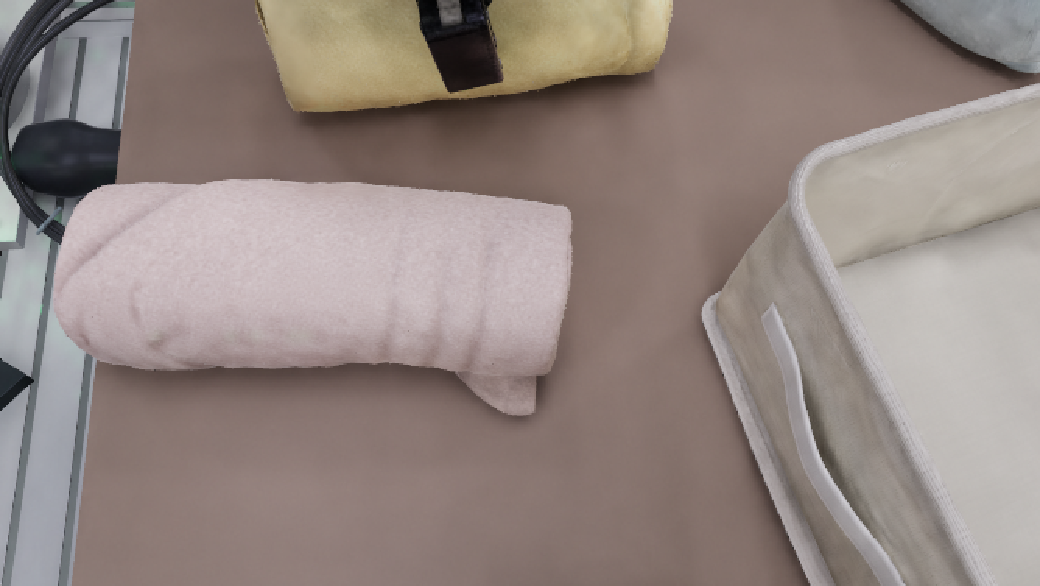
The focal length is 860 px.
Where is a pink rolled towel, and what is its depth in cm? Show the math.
Pixel: (246, 253)
Endpoints: (59, 250), (563, 312)
Span in the image = √((563 - 59)² + (312 - 250)²) = 508 px
True span ≈ 21.3 cm
Depth = focal length × true span / span in the image = 860 × 21.3 / 508 = 36.1 cm
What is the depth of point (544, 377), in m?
0.437
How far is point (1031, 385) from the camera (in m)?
0.458
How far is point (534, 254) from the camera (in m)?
0.380
